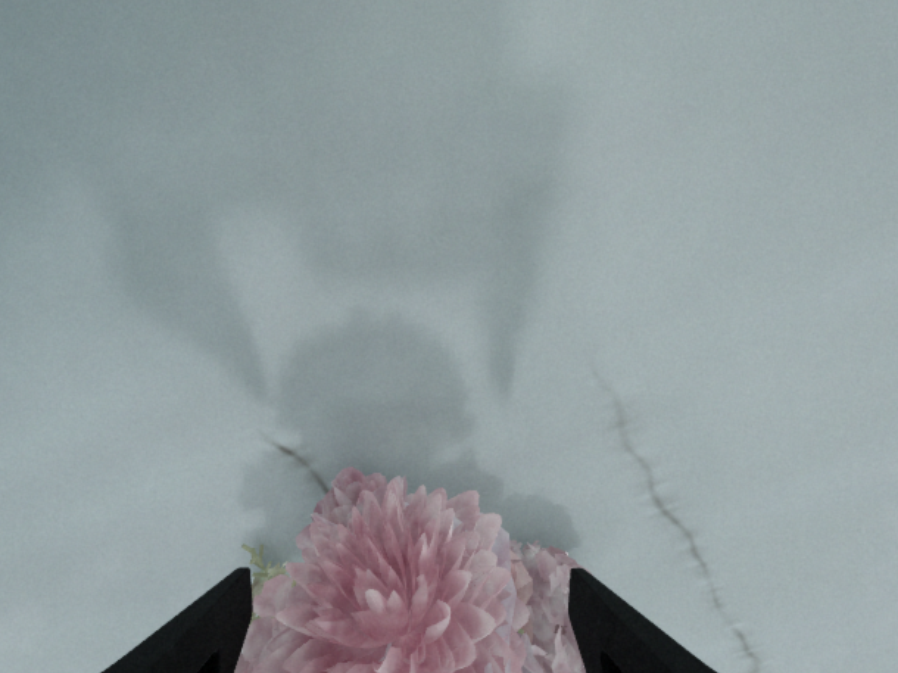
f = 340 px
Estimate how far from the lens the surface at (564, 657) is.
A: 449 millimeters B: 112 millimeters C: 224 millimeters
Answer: B
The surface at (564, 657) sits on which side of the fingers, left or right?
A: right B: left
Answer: A
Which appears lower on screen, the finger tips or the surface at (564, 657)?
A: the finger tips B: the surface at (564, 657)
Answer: B
